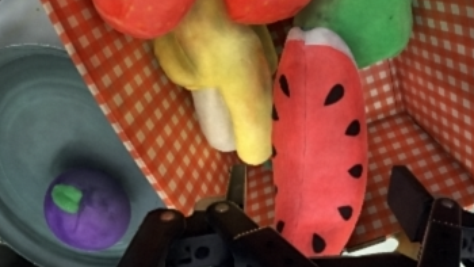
Prompt: How deep is the spot at pixel 62,256 relative to the fingertips, in the gripper's pointing direction?
Response: Roughly 4.2 inches.

Prompt: How big is the sideways gap from the hand to the spot at pixel 62,256, and which way?
Response: Probably 9.4 inches left.

